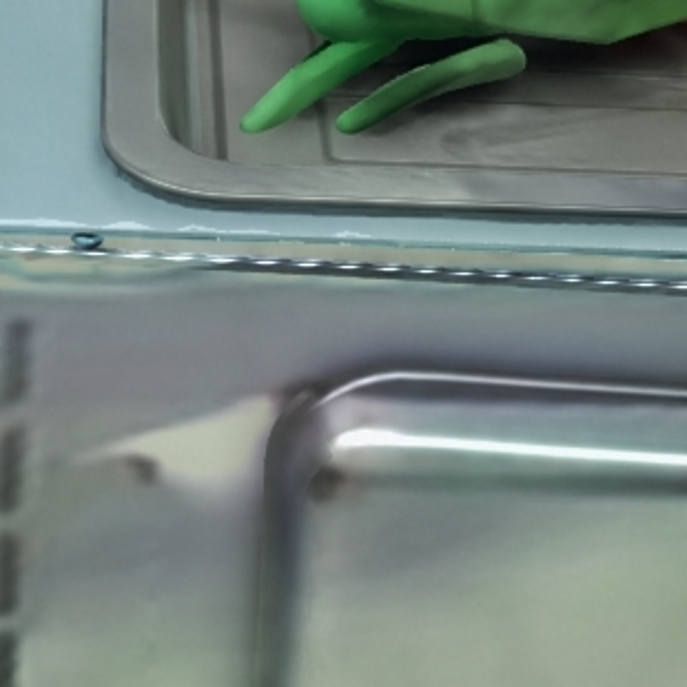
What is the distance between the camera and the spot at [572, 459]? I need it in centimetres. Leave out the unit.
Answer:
38.9
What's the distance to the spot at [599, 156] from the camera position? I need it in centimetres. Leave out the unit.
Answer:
41.8
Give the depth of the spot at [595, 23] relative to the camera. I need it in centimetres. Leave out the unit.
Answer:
42.8
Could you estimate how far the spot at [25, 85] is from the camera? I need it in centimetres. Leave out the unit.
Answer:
40.6
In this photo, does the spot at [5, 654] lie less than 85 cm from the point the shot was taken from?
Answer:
yes
